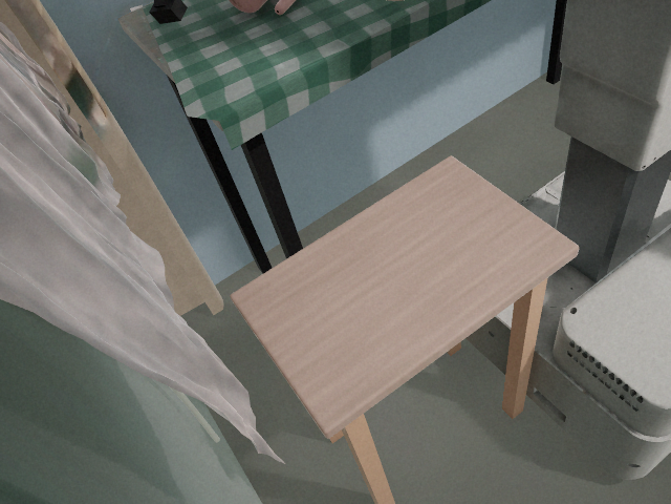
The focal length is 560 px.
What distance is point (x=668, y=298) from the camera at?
0.811 m
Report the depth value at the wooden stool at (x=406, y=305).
0.741 m
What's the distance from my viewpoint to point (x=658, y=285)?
0.822 m
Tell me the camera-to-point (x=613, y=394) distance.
0.860 m
